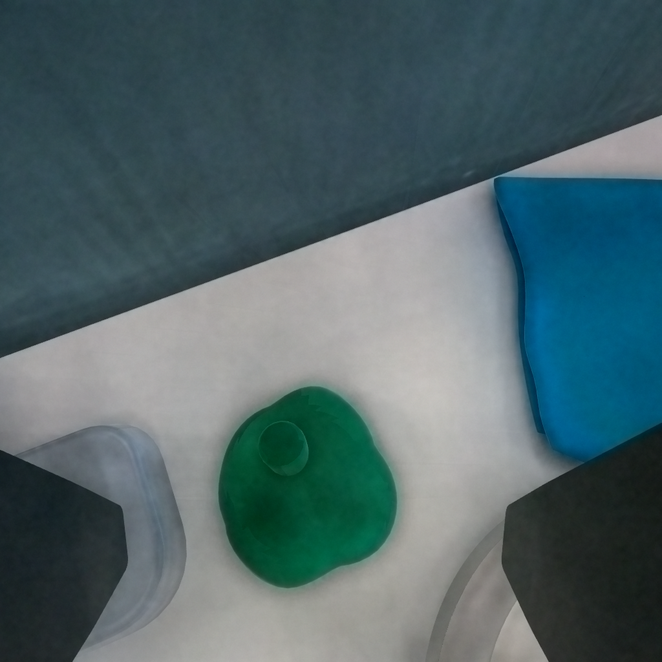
how far away is the spot at pixel (326, 28) from the camera in this shot
[A] 12.2 centimetres
[B] 17.1 centimetres
=> A
how far away is the green pepper located at (317, 519) from the camera in this shot
[A] 6.3 centimetres
[B] 28.1 centimetres
[C] 13.3 centimetres
=> C
how far away is the spot at pixel (34, 422) from the camera in this shot
[A] 16.9 centimetres
[B] 9.7 centimetres
=> A
how far away is the spot at pixel (252, 598) from the camera in this shot
[A] 7.0 centimetres
[B] 15.3 centimetres
=> B
how far away is the spot at pixel (157, 470) from the camera in this shot
[A] 30.0 centimetres
[B] 4.4 centimetres
[C] 15.9 centimetres
[D] 8.4 centimetres
=> C
